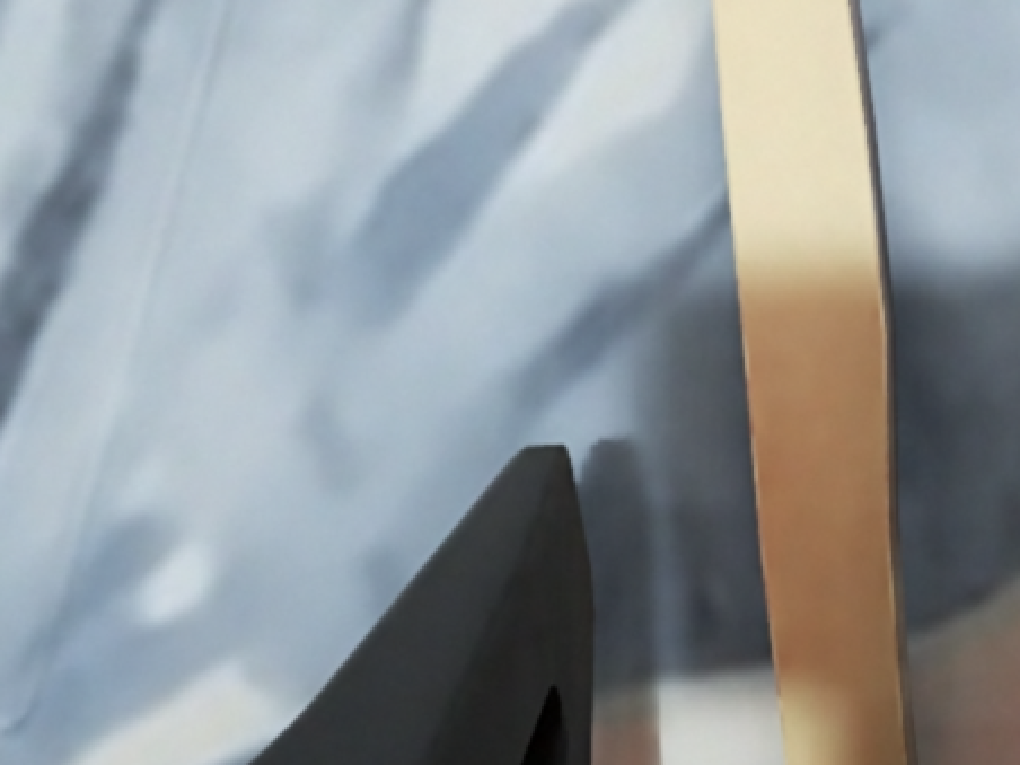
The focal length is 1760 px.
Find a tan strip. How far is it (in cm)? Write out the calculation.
Position in the image: (763, 28)
Endpoints: (753, 466), (897, 453)
Apparent size = sqrt((897 - 753)**2 + (466 - 453)**2) = 145 px
Actual size ~ 1.1 cm
Distance from the camera = focal length * actual size / apparent size = 1760 * 1.1 / 145 = 13.4 cm
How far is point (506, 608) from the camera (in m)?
0.09
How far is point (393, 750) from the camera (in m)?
0.08
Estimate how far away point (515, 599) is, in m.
0.09
